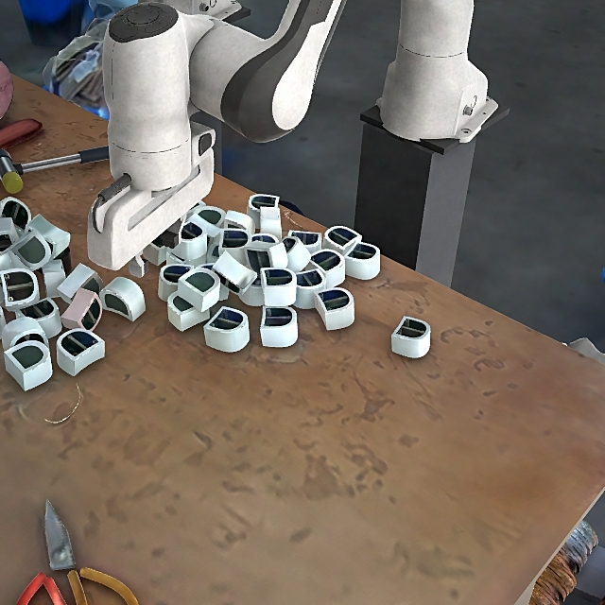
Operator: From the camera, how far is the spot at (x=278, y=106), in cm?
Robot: I'd say 97.3 centimetres.
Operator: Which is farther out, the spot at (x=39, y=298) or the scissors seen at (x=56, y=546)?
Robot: My answer is the spot at (x=39, y=298).
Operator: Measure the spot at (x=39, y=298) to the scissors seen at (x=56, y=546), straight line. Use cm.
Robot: approx 39.4 centimetres
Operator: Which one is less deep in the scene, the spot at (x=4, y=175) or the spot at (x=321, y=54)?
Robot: It's the spot at (x=321, y=54).
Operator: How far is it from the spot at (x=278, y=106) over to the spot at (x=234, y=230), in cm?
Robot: Estimated: 30.5 centimetres.
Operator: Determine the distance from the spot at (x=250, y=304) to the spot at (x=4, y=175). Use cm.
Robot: Roughly 44.6 centimetres.
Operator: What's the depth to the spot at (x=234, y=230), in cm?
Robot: I'd estimate 125.3 centimetres.
